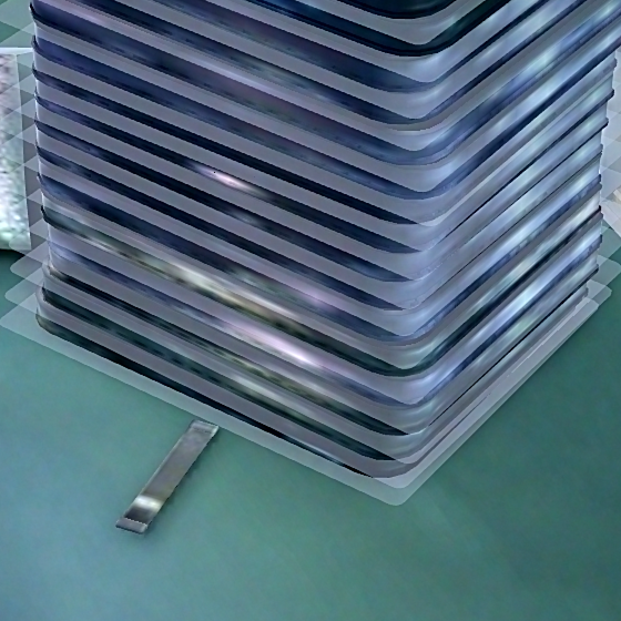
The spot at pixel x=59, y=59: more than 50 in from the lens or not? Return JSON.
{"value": false}
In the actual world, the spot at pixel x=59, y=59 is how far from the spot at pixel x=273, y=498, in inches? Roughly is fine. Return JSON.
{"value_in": 5}
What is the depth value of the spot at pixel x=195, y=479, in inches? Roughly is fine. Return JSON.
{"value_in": 24}
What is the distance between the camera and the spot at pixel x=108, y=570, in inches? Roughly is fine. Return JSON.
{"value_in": 23}
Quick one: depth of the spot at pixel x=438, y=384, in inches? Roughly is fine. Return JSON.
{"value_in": 23}
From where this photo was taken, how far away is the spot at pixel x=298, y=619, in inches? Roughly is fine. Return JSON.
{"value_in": 22}
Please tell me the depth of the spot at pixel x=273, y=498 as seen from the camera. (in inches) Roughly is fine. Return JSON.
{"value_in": 24}
